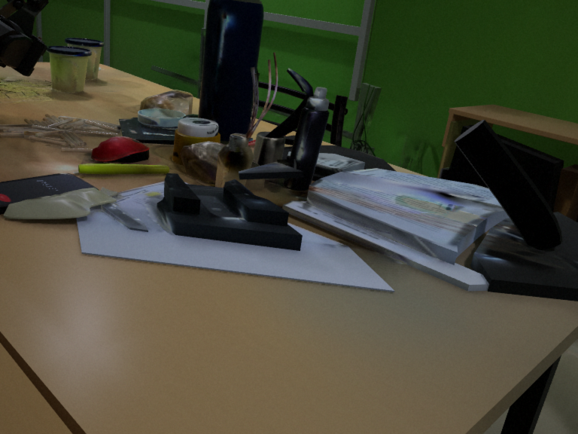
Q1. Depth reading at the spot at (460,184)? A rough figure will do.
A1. Approximately 94 cm.

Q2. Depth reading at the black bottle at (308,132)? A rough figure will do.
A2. Approximately 84 cm.

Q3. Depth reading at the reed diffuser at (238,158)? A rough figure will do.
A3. Approximately 81 cm.

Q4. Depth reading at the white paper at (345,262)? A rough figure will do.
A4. Approximately 65 cm.

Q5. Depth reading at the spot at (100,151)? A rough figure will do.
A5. Approximately 89 cm.

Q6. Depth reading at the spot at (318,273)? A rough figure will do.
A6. Approximately 61 cm.

